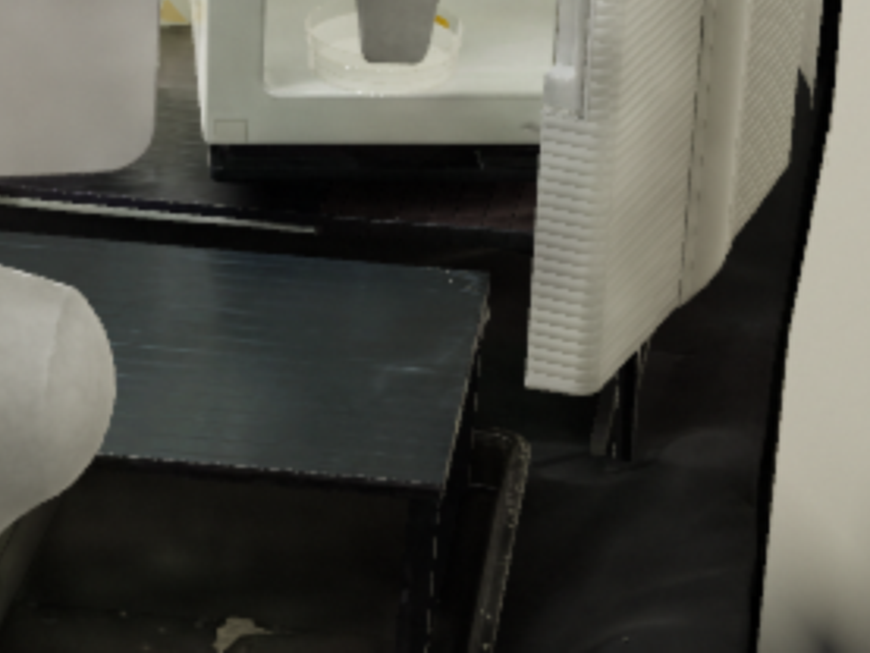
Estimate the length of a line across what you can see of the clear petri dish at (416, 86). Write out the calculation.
True size: about 8.7 cm
Edge pixels: (311, 73), (455, 76)
Size in pixels = sqrt((455 - 311)^2 + (76 - 73)^2) = 144 px
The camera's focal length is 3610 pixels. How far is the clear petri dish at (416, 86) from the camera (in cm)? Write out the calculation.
Distance from the camera = focal length * true size / size in pixels = 3610 * 8.7 / 144 = 218.1 cm
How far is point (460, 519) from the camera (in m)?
2.18
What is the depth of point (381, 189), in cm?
222.9
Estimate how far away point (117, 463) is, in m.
1.94
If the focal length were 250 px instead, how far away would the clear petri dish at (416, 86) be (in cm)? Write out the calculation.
Distance from the camera = focal length * true size / size in pixels = 250 * 8.7 / 144 = 15.1 cm
